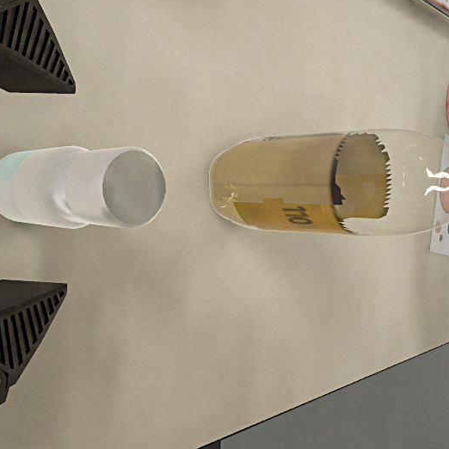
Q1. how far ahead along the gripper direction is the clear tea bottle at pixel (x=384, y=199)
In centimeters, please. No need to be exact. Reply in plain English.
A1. Ignoring sideways offset, the clear tea bottle at pixel (x=384, y=199) is ahead of the fingertips along the approach axis by 6 cm.

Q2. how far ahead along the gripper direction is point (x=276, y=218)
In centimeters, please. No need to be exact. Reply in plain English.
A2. Ignoring sideways offset, point (x=276, y=218) is ahead of the fingertips along the approach axis by 11 cm.

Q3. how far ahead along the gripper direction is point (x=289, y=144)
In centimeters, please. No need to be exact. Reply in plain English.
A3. Ignoring sideways offset, point (x=289, y=144) is ahead of the fingertips along the approach axis by 11 cm.

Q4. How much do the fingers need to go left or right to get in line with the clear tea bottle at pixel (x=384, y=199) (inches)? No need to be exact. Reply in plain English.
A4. Laterally, the clear tea bottle at pixel (x=384, y=199) lies away from the gripper tips by 6 in to the right.

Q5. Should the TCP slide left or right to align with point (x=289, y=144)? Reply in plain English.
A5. The side of the gripper that point (x=289, y=144) is on is the right.

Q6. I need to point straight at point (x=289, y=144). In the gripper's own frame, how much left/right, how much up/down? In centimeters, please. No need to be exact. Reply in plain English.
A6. The alignment correction needed for point (x=289, y=144) in the gripper's frame is 10 cm to the right and 3 cm up.

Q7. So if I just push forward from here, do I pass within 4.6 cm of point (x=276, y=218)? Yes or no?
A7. no

